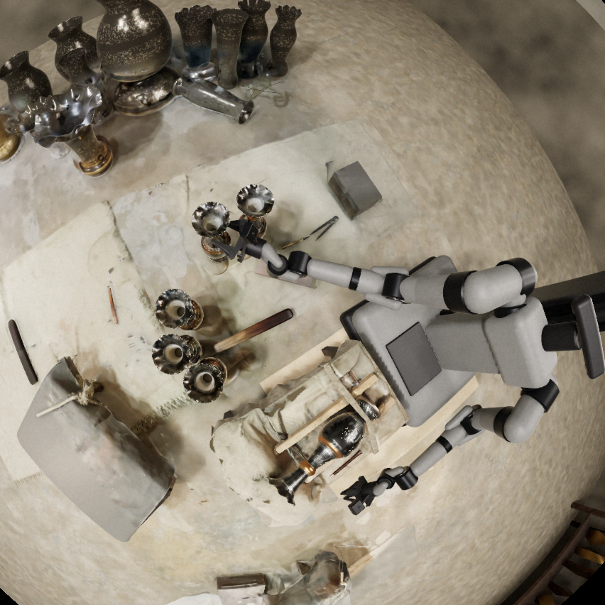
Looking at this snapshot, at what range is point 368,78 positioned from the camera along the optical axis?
4.167ft

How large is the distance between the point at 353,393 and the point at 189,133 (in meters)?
1.160

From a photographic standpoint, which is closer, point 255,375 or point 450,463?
point 255,375

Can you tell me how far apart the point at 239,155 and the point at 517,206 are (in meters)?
1.637

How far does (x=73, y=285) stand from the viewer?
2.757 feet

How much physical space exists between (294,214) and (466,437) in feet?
3.272

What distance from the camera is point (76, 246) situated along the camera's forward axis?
856 millimetres

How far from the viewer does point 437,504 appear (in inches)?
41.38

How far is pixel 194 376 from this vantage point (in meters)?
0.647

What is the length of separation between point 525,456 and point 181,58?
296.5 cm

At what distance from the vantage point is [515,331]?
19.29 inches

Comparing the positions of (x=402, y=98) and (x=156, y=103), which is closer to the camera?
(x=156, y=103)

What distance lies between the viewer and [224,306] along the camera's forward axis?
96.5cm

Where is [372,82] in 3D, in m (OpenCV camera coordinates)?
(0.414, -1.232, 1.271)

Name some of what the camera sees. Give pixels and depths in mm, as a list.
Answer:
- curved grey panel (90,456): 569 mm
- ruffled metallic vase (64,118): 633 mm

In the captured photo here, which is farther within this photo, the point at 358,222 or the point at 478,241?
the point at 478,241

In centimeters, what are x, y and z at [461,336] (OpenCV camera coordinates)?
(43.1, 9.6, 70.2)

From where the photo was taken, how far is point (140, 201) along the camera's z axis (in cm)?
93.6
